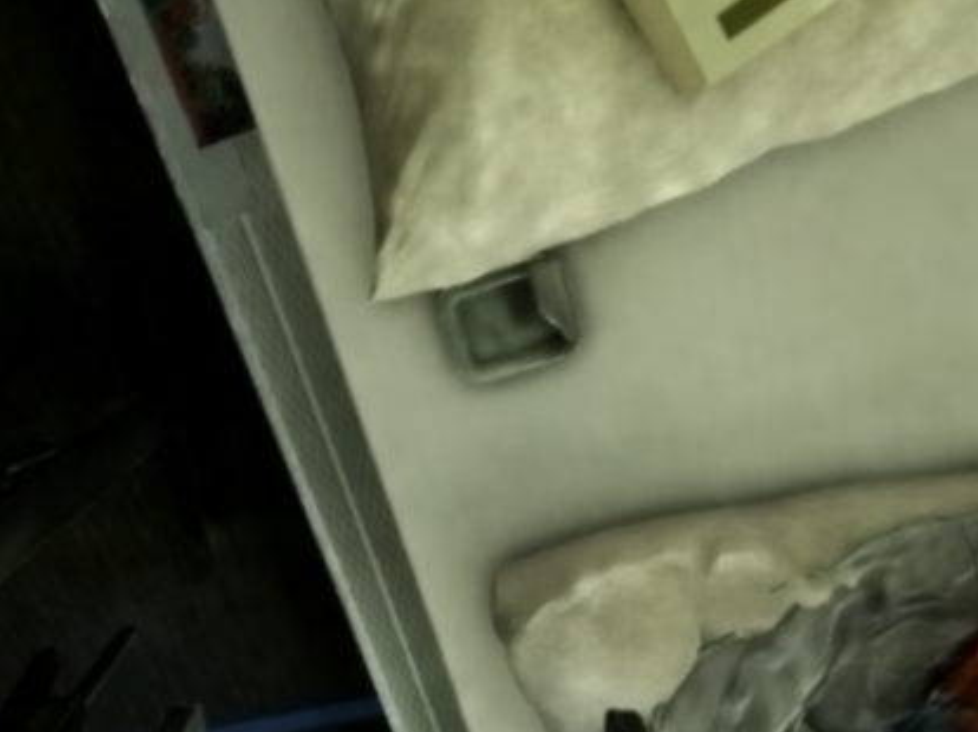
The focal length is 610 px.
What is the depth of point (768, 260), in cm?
24.5
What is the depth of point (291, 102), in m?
0.229
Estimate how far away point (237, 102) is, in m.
0.412
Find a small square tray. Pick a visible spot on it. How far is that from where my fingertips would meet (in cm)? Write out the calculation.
Where the fingertips would meet: at (404, 700), depth ≈ 14.3 cm
Small square tray: at (492, 317), depth ≈ 25.0 cm
Forward = object depth − fingertip depth = 25.0 − 14.3 = 10.7 cm
Right of the fingertips ≈ 3.5 cm
Down from the fingertips ≈ -10.6 cm
Straight-line distance = √(forward² + right² + down²) = √(10.7² + 3.5² + (-10.6)²) = 15.5 cm
